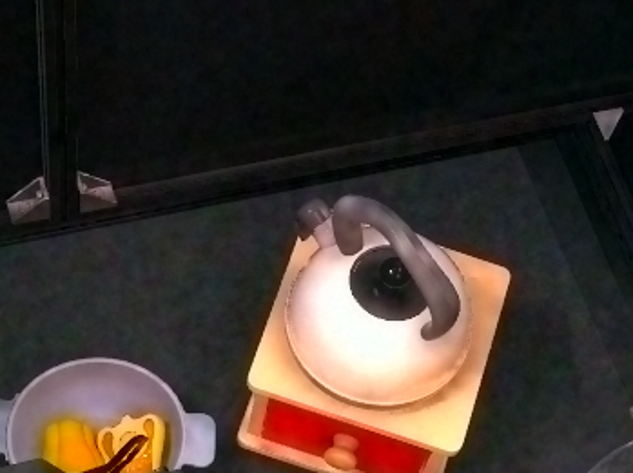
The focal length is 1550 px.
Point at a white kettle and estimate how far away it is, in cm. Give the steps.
Location: (439, 334)
Endpoints: (287, 302), (471, 302)
Span in pixels = 471 - 287 = 184 px
Actual span ≈ 12.2 cm
Depth = focal length × actual span / span in pixels = 1550 × 12.2 / 184 = 102.8 cm
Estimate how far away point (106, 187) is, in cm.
116.8
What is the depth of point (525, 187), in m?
1.28
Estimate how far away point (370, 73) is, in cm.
116.3
